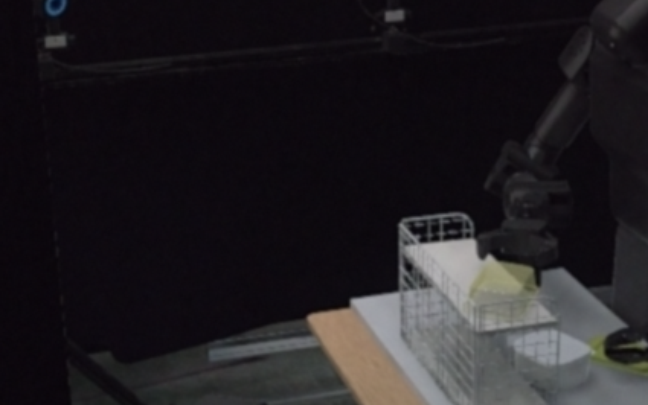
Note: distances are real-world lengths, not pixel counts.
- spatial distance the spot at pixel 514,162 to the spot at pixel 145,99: 0.97m
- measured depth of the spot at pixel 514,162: 2.83m
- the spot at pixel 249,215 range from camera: 3.41m
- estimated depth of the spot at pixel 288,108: 3.38m
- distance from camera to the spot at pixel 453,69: 3.43m
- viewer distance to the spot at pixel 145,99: 3.24m
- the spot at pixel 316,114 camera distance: 3.41m
